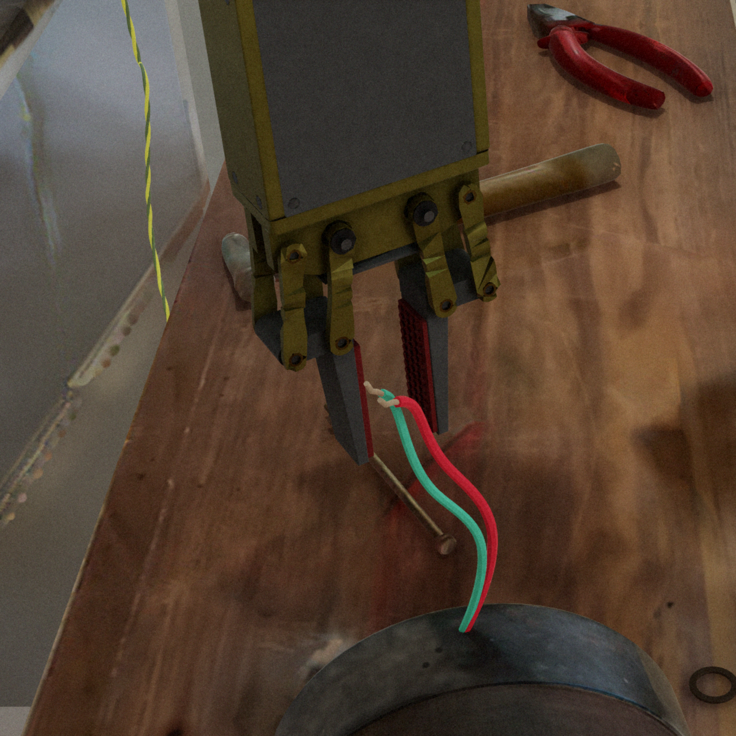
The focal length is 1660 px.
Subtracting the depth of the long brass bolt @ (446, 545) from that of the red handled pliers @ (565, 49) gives 36.2cm.
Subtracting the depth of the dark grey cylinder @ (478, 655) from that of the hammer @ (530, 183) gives 44.7cm.
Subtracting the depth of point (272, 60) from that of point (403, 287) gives 10.9cm.
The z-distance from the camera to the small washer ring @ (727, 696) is 60.3cm.
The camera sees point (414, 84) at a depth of 59.6cm.
